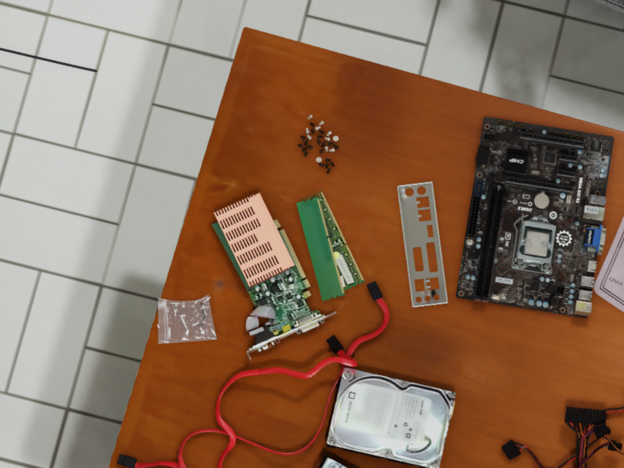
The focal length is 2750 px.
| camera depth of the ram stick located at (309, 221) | 3.56 m |
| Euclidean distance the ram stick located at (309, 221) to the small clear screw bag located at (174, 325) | 0.22 m |
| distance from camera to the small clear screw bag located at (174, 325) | 3.54 m |
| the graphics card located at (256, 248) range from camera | 3.53 m |
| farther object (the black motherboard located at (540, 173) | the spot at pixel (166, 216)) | the spot at pixel (166, 216) |
